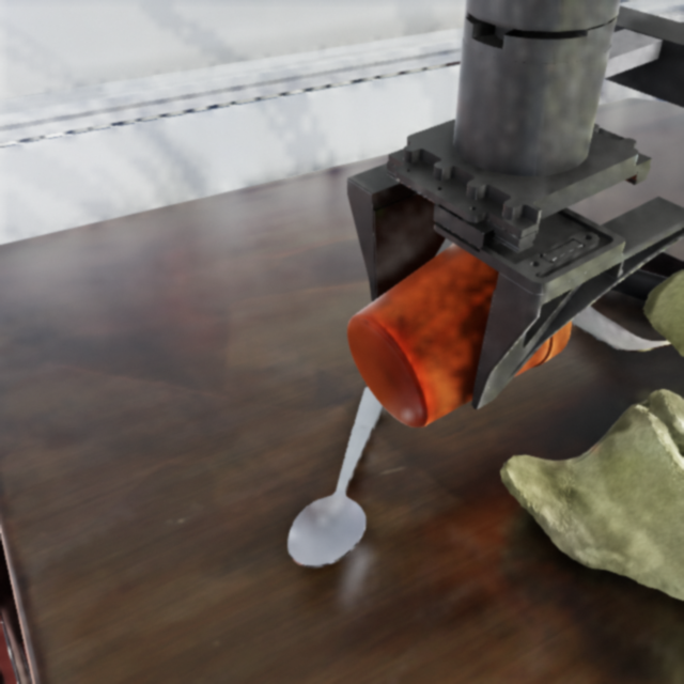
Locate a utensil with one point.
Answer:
(634,343)

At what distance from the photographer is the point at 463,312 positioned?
12.72 inches

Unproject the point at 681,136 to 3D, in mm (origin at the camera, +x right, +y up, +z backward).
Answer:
(421, 255, -899)

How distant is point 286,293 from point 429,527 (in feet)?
0.946

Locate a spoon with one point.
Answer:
(320,528)

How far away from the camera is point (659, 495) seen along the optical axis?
0.300 meters

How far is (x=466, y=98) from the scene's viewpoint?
28.9 cm

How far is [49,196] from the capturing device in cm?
76.7

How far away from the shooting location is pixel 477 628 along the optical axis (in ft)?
0.948

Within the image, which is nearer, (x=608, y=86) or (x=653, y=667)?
(x=653, y=667)

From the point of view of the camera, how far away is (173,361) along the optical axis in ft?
1.645

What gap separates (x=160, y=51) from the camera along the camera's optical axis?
30.44 inches

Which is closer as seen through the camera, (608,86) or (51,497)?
(51,497)

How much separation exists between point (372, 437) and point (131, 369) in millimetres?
188

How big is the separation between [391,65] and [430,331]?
0.678 metres

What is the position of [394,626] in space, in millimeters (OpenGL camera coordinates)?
(21, -115, -293)

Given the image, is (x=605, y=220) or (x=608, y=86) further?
(x=608, y=86)

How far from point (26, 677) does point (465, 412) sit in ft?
1.852

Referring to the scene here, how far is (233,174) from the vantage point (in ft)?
2.816
